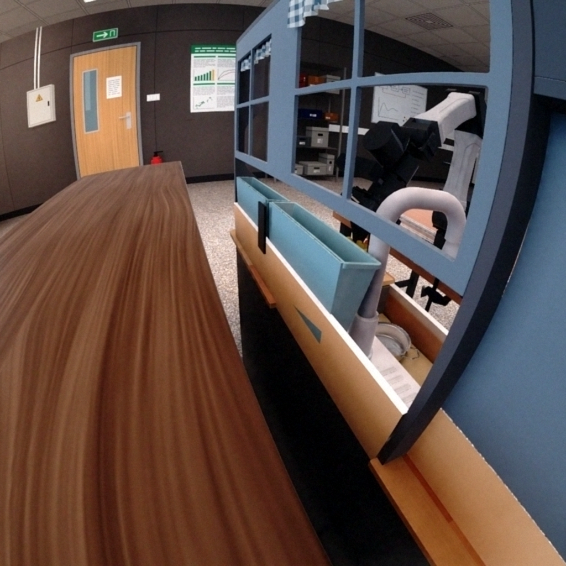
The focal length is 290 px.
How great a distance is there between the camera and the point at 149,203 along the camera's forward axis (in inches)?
21.70

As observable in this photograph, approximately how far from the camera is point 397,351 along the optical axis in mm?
545

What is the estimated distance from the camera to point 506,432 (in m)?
0.149

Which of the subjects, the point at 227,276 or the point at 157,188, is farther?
the point at 227,276

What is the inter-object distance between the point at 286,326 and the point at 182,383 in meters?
0.319

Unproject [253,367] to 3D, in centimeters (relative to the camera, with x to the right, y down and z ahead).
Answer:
(-8.8, 25.8, 85.1)

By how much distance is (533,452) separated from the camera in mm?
123

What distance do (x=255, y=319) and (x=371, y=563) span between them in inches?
23.14

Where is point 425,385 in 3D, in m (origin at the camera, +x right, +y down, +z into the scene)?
(0.110, 0.079, 0.195)

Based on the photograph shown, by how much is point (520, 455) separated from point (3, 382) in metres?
0.405

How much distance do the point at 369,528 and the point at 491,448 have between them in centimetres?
24.7

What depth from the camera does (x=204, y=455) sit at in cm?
13.6

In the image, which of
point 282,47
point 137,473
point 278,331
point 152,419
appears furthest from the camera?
point 278,331

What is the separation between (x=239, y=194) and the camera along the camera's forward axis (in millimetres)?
686

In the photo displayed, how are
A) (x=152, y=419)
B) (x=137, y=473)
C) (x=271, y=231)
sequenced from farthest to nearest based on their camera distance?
(x=271, y=231) → (x=152, y=419) → (x=137, y=473)

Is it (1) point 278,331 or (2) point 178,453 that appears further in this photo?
(1) point 278,331

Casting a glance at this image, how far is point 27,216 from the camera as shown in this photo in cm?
53.0

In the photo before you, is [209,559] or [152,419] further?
[152,419]

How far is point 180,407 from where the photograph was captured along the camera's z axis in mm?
163

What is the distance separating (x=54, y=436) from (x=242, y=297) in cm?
70.3

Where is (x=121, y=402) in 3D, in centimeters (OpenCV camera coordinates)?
(-10.6, 7.9, 15.8)

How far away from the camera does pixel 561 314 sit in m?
0.113

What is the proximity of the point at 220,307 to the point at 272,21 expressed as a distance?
44.0 cm
